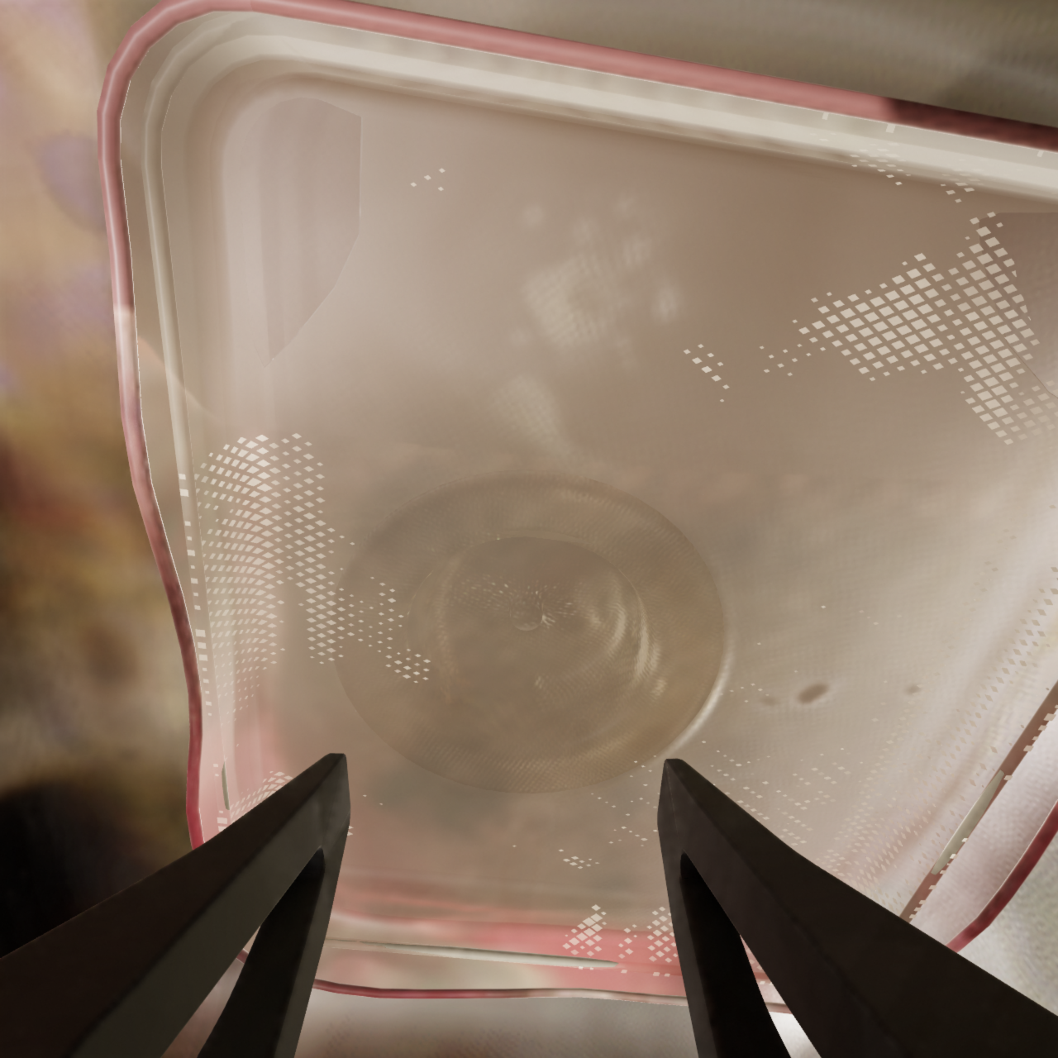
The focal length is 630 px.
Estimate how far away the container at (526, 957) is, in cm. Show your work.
Physical span ≈ 8.9 cm
Opposite edges: (366, 944), (616, 965)
Span in pixels = √((616 − 366)² + (965 − 944)²) = 251 px
Distance from the camera = focal length × physical span ÷ span in pixels = 630 × 8.9 ÷ 251 = 22.3 cm
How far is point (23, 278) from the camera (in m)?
0.142
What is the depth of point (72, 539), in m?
0.174
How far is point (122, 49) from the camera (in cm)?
9.5
